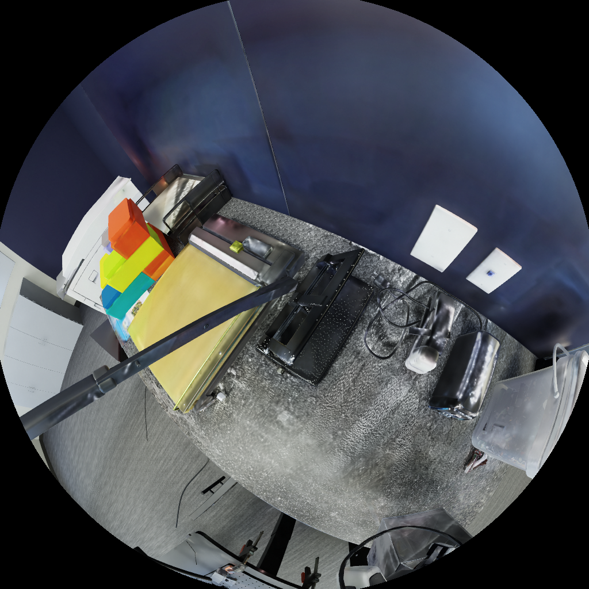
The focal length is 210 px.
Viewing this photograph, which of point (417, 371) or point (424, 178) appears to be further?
point (417, 371)

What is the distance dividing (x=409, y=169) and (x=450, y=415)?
1.414 feet

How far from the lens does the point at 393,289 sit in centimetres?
38.5

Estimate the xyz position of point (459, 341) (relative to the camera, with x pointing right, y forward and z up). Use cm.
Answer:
(34.1, 32.8, -9.7)

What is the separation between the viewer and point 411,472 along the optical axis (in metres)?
0.26

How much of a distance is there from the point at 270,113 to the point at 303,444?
2.052 feet

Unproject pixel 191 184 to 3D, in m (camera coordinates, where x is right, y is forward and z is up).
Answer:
(-0.351, 0.582, 0.377)

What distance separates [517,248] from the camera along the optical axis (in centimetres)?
19.0

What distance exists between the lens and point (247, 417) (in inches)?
14.32

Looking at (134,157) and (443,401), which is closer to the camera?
(443,401)

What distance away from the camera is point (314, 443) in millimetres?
326

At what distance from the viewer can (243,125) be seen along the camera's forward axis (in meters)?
0.33

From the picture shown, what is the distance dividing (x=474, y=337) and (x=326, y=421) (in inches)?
12.71

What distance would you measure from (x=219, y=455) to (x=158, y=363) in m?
0.25

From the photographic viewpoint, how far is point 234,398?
38.4 centimetres

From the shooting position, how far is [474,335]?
28.0 cm

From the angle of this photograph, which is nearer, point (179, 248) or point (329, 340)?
point (329, 340)

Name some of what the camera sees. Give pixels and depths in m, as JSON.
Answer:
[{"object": "yellow rectangular slab", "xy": [210, 271], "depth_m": 0.453}, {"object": "yellow big block", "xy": [132, 267], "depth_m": 0.454}, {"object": "black wire tray", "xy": [211, 189], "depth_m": 0.543}, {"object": "blue block", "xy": [111, 301], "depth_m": 0.457}, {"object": "black electric pencil sharpener", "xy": [467, 364], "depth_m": 0.257}]
